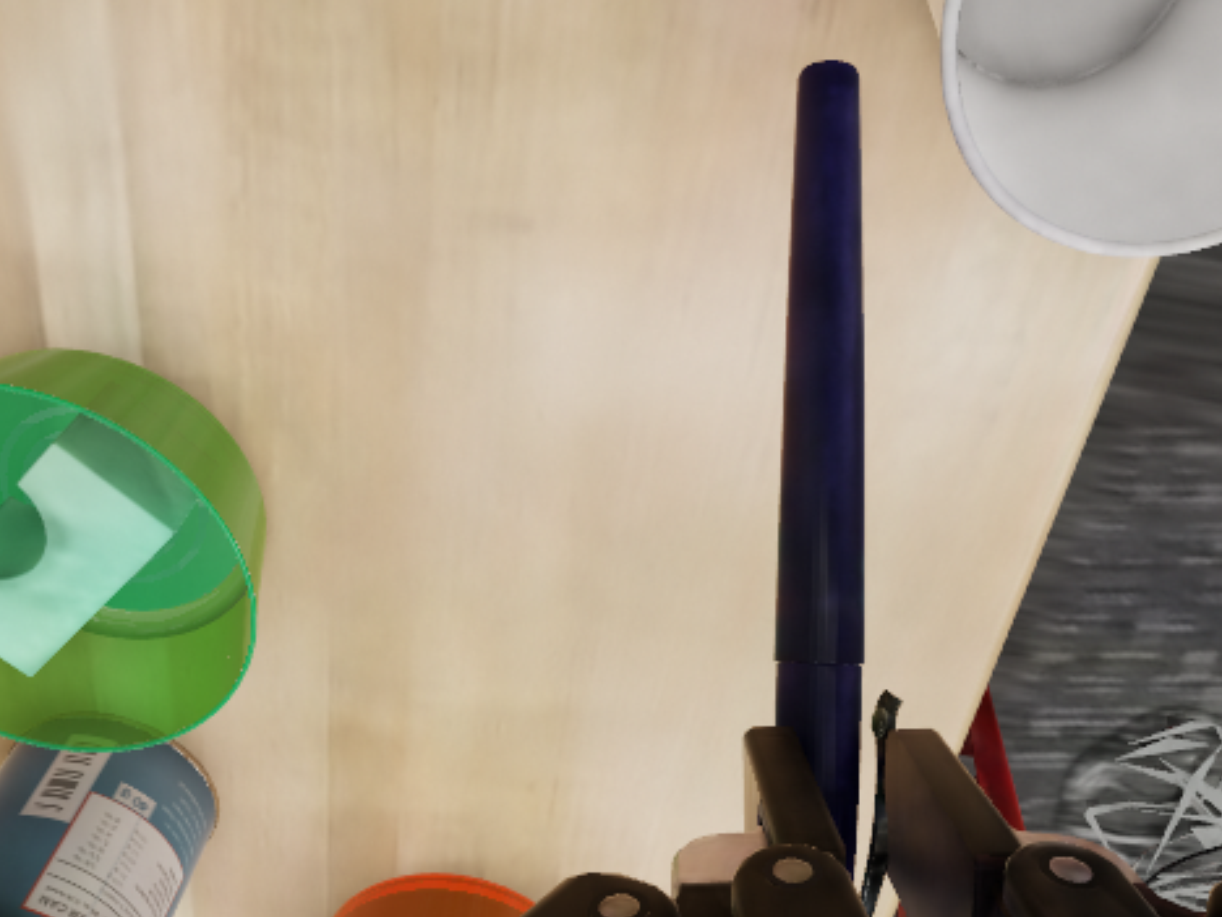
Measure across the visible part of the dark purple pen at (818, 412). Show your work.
Physical size: about 8.9 cm
Edges: (818, 62), (818, 662)
Size in pixels = 662 - 62 = 600 px
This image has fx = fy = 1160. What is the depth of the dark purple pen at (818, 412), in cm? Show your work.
Distance = focal length * physical size / size in pixels = 1160 * 8.9 / 600 = 17.2 cm
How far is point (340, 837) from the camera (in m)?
0.419
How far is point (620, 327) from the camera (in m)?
0.308
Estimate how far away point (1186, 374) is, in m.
1.324
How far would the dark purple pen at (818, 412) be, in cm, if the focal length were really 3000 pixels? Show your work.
Distance = focal length * physical size / size in pixels = 3000 * 8.9 / 600 = 44.5 cm
